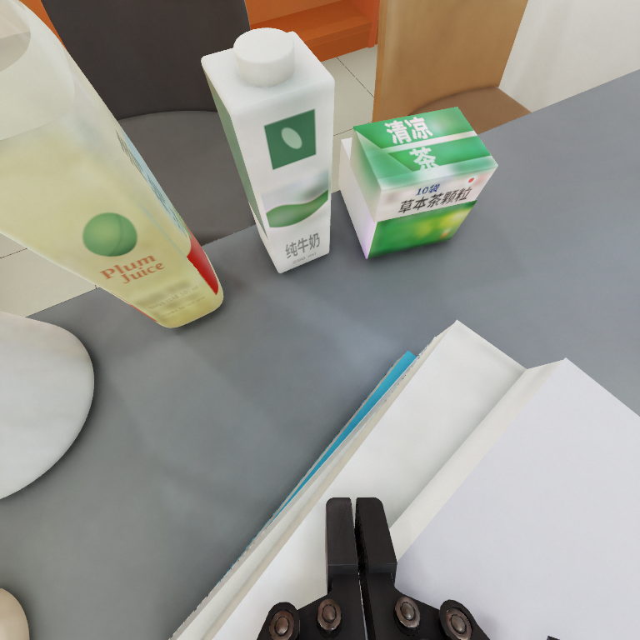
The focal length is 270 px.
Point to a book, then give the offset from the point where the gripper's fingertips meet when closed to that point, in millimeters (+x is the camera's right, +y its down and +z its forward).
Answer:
(197, 621), offset (-62, 63, 23)

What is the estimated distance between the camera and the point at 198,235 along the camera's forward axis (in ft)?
1.91

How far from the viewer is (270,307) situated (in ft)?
0.74

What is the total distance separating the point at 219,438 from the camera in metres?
0.19

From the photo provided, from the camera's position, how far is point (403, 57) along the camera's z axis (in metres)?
0.57

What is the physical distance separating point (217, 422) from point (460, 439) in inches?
6.19

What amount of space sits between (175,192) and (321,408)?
0.65m

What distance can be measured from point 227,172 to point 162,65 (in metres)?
0.30

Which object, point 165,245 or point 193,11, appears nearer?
point 165,245

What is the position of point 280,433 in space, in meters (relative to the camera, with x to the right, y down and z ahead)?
(-0.028, 0.080, 0.189)

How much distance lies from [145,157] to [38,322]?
0.65 meters

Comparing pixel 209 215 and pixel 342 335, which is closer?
pixel 342 335

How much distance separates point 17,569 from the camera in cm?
16.4

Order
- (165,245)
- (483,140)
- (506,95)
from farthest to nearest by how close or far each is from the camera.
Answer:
(506,95), (483,140), (165,245)

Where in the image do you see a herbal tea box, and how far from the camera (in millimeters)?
(440, 162), 176 millimeters

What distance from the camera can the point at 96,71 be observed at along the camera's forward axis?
2.060 ft

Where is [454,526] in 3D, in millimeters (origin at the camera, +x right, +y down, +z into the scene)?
(42, 64, 83)

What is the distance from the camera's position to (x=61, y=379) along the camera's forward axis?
177 mm

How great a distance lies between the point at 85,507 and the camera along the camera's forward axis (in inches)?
6.88
